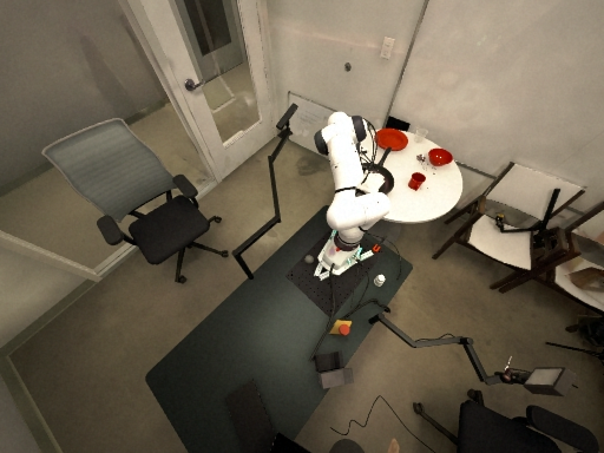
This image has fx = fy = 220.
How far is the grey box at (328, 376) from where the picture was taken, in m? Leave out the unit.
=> 0.85
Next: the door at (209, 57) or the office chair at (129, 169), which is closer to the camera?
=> office chair
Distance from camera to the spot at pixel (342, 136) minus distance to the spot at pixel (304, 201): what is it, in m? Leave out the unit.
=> -1.60
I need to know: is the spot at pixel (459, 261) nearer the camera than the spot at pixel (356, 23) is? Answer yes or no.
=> No.
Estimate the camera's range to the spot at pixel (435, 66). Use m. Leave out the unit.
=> 1.52
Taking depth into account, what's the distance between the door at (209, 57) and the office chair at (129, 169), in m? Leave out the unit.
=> 1.10
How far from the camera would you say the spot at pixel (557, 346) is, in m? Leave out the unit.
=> 1.62
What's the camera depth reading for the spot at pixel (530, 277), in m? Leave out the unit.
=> 1.65
